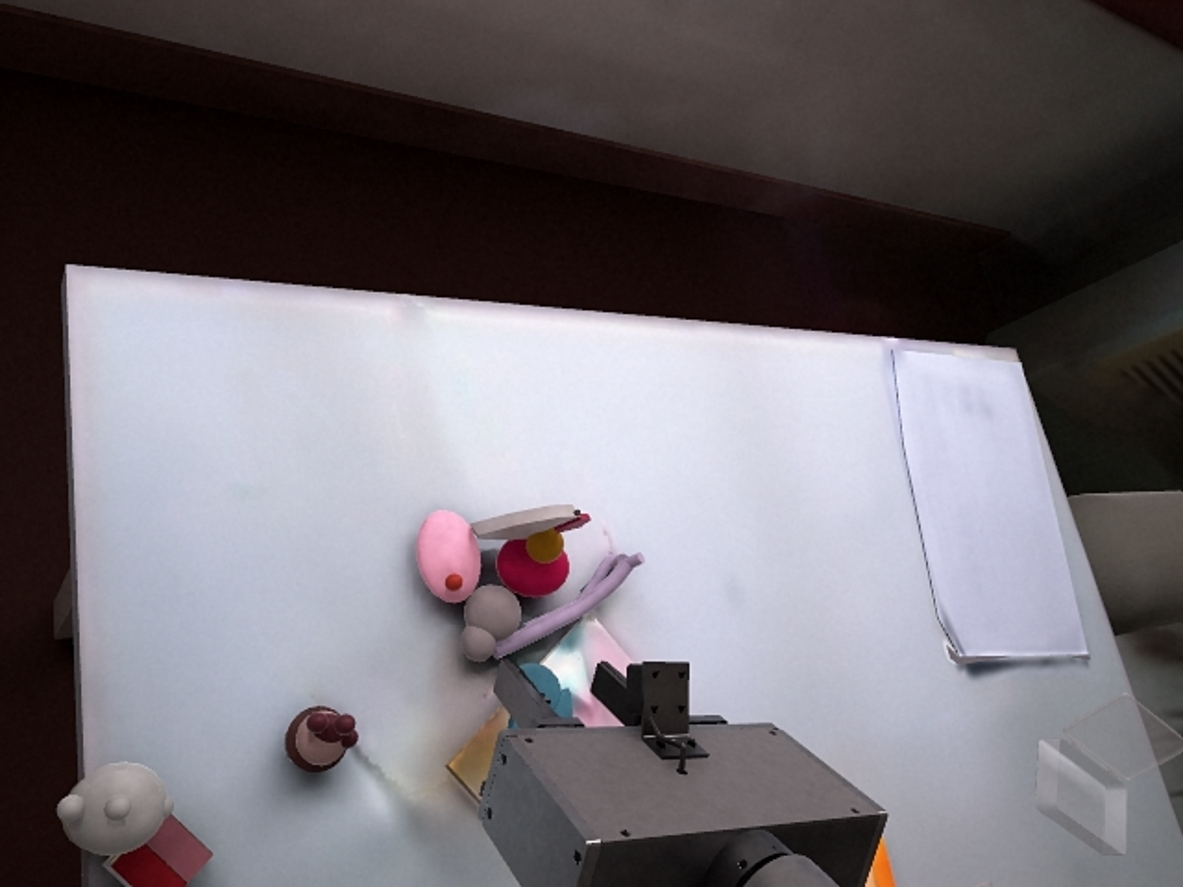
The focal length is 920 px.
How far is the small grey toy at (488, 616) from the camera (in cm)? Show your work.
Real size ≈ 4.2 cm
Edges: (462, 643), (512, 593)
Apparent size = √((512 − 462)² + (643 − 593)²) = 71 px
Depth = focal length × real size ÷ apparent size = 920 × 4.2 ÷ 71 = 54.4 cm
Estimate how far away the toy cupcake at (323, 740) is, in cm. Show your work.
Real size ≈ 3.1 cm
Edges: (298, 715), (341, 758)
Apparent size = √((341 − 298)² + (758 − 715)²) = 61 px
Depth = focal length × real size ÷ apparent size = 920 × 3.1 ÷ 61 = 46.8 cm
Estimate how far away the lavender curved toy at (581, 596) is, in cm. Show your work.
Real size ≈ 10.3 cm
Edges: (509, 653), (638, 552)
Apparent size = √((638 − 509)² + (653 − 552)²) = 164 px
Depth = focal length × real size ÷ apparent size = 920 × 10.3 ÷ 164 = 57.8 cm
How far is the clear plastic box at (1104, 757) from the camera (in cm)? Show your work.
Real size ≈ 12.3 cm
Edges: (1065, 829), (1136, 700)
Apparent size = √((1136 − 1065)² + (829 − 700)²) = 147 px
Depth = focal length × real size ÷ apparent size = 920 × 12.3 ÷ 147 = 77.0 cm
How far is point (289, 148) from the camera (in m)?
1.458
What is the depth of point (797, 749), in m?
0.467
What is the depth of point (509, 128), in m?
1.602
